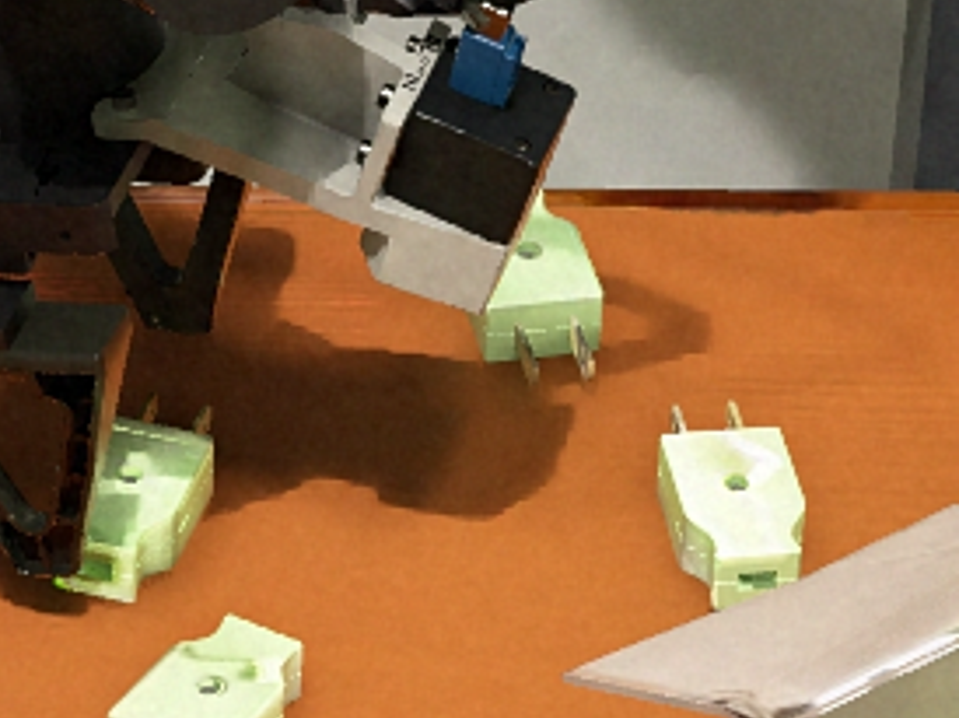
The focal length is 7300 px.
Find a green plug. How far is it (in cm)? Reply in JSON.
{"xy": [733, 502], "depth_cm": 159.1}
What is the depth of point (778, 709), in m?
1.41
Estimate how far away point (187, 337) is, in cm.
166.3
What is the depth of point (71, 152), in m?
1.52
